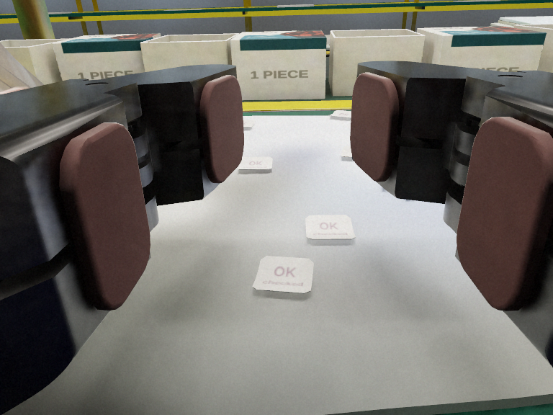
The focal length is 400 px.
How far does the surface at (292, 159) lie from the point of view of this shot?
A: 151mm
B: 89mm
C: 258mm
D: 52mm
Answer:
C: 258mm
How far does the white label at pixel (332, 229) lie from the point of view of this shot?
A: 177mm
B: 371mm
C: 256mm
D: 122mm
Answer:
A: 177mm
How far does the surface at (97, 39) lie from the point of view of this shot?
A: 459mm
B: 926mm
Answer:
A: 459mm
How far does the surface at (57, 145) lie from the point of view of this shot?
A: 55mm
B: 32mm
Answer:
A: 55mm
